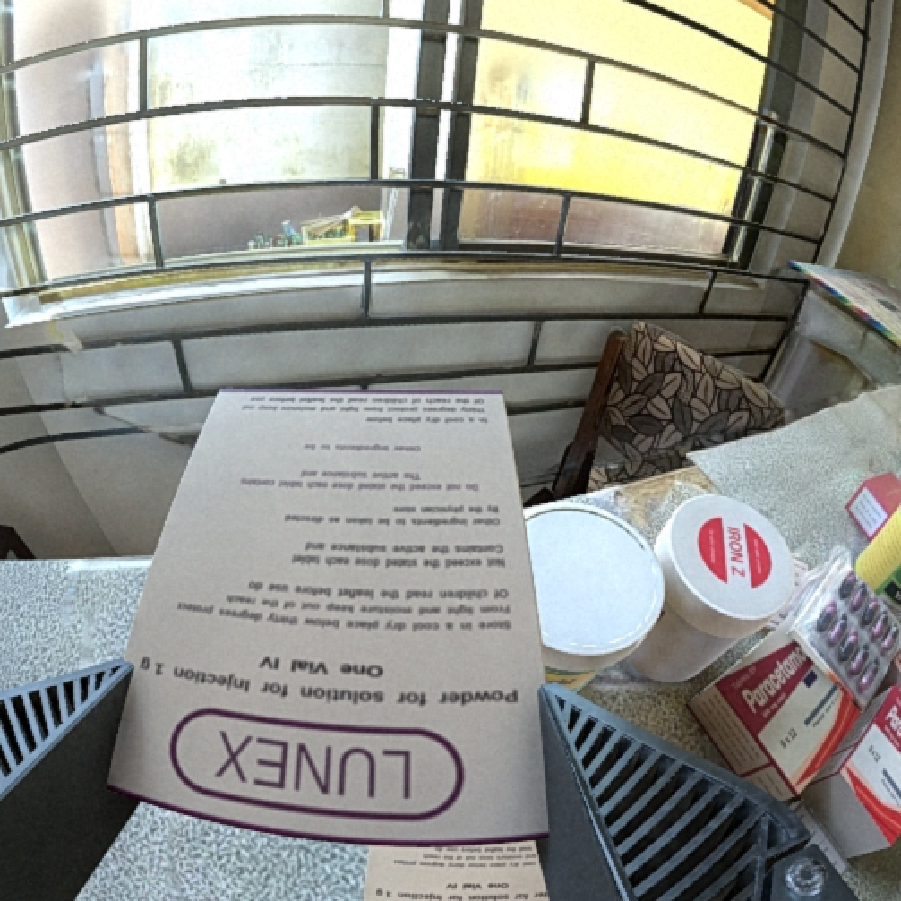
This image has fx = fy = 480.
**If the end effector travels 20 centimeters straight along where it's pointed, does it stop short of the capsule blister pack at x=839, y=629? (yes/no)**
No.

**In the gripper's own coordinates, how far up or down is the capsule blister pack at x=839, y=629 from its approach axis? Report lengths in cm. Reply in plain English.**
It's 9.3 centimeters down.

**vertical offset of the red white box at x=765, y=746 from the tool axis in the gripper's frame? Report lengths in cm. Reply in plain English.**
Shift 12.9 centimeters down.

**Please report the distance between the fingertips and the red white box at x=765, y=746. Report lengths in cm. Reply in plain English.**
I estimate 24.5 centimeters.

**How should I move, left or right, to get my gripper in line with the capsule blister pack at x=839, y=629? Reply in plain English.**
I'd say right.

